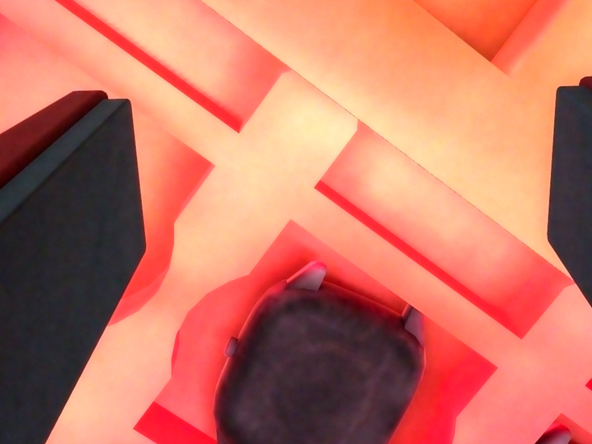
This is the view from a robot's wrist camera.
the point at (91, 40) farther than the point at (79, 128) by (centimetres):
8
the point at (392, 231) depth from viewpoint (centimetres):
20
the point at (26, 103) z distance from camera (centimetres):
19
the point at (555, 275) z-depth (centimetres):
20
depth at the point at (357, 248) (centimetres):
19
